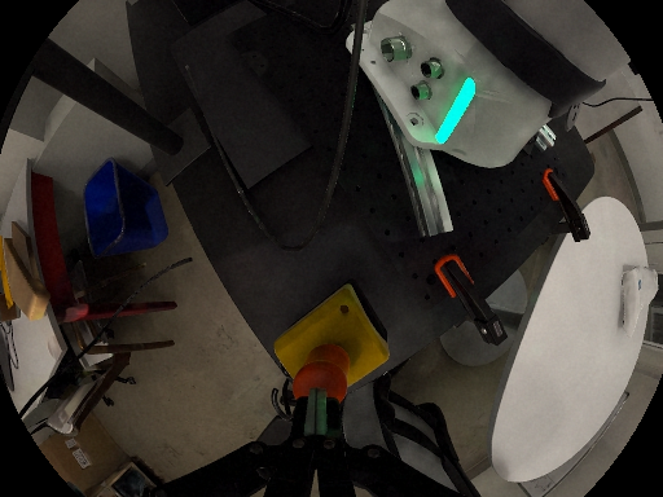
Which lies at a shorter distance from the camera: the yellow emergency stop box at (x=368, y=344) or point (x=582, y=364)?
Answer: yellow emergency stop box at (x=368, y=344)
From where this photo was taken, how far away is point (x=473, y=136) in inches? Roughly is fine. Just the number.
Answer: 6
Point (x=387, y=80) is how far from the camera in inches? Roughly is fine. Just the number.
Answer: 7
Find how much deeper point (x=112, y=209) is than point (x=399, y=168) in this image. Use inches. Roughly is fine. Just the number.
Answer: 25
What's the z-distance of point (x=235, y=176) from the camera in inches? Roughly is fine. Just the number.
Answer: 9
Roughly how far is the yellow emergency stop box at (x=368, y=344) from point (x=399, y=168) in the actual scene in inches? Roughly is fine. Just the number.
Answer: 7
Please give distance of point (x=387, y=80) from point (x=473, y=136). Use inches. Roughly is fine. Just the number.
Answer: 4
